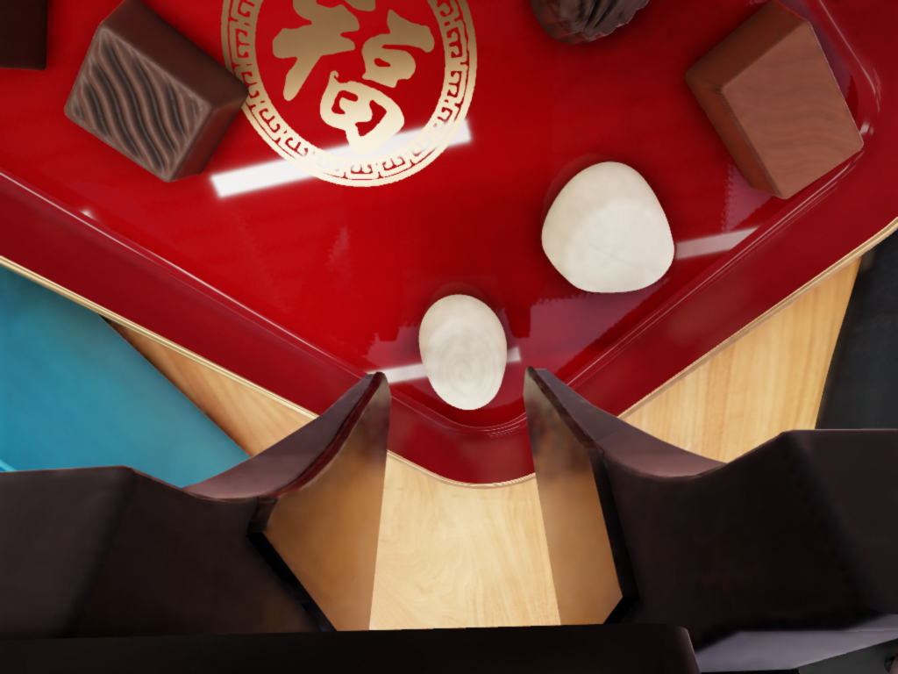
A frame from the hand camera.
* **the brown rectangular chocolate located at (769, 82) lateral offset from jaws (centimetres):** right by 6.5
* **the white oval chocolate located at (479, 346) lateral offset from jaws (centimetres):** right by 0.8
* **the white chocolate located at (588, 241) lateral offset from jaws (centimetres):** right by 3.2
